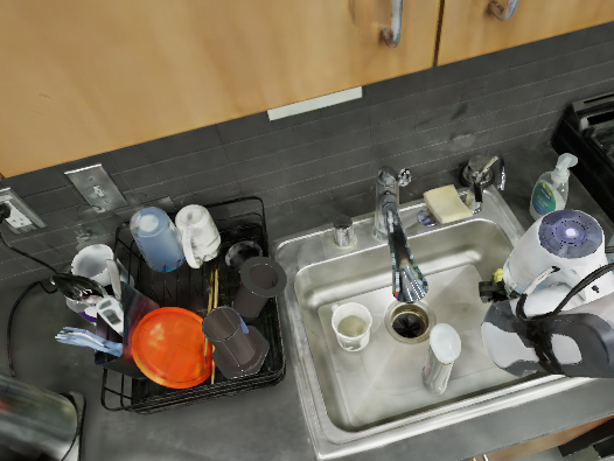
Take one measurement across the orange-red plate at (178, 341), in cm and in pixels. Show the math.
Actual span ≈ 15.1 cm
Opposite edges: (171, 307), (171, 387)
Span in pixels = 387 − 307 = 80 px
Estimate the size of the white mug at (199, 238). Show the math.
Actual span ≈ 11.8 cm
Opposite edges: (186, 206), (208, 260)
Span in pixels = √((208 − 186)² + (260 − 206)²) = 58 px
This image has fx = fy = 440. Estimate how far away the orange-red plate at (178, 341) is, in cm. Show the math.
Distance = focal length × actual span / span in pixels = 440 × 15.1 / 80 = 83.0 cm
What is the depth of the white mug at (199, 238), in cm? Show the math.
Distance = focal length × actual span / span in pixels = 440 × 11.8 / 58 = 89.5 cm
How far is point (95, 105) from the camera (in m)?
0.403
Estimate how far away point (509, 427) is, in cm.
74.9
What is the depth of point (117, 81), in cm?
39.1
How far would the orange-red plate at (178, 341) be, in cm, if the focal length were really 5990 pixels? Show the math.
Distance = focal length × actual span / span in pixels = 5990 × 15.1 / 80 = 1130.6 cm
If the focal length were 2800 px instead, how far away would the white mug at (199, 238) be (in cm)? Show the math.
Distance = focal length × actual span / span in pixels = 2800 × 11.8 / 58 = 569.7 cm
